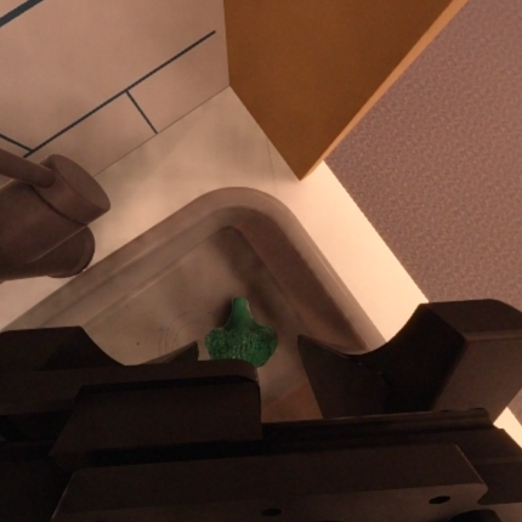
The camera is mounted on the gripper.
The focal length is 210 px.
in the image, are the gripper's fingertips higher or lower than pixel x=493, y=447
higher
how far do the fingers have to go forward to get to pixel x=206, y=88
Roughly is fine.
5 centimetres
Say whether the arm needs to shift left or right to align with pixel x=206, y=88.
left
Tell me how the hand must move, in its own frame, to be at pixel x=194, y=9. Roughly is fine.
2 centimetres to the left / 18 centimetres up / 1 centimetre forward
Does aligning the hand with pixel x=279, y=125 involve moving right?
yes
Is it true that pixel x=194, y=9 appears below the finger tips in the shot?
no
